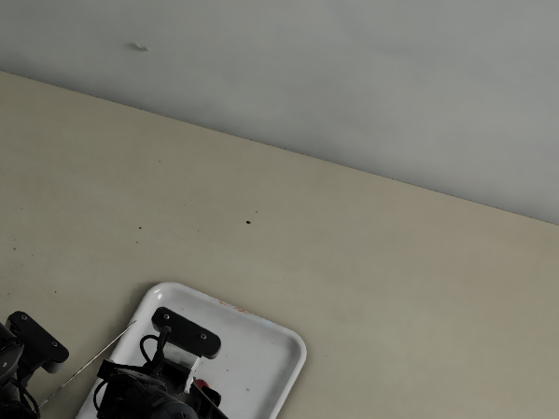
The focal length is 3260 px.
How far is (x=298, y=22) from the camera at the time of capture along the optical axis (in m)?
3.554

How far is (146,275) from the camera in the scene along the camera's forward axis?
365.9 cm

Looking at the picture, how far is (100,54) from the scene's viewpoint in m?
3.714

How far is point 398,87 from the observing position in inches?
141.63

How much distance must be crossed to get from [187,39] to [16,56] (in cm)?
23.8

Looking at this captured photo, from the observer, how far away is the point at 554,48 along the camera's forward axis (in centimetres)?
345.8

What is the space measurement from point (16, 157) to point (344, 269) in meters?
0.401

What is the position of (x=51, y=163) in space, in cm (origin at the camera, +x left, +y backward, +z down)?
(26.1, -373.3, -5.2)

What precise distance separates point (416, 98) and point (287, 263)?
244 mm

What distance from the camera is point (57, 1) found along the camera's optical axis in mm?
3653

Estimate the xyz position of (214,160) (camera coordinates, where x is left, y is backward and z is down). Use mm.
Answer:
(75, -3748, -57)

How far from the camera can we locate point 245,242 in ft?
12.108

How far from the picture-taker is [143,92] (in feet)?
12.310

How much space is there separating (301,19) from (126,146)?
31.7 cm

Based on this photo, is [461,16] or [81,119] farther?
[81,119]

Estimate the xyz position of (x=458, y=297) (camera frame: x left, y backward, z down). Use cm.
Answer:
(-20.2, -366.7, 9.9)

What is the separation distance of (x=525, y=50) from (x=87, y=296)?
0.571 m

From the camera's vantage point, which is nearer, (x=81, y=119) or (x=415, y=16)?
(x=415, y=16)

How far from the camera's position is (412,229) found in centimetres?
371.2

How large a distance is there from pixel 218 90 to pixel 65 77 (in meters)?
0.193
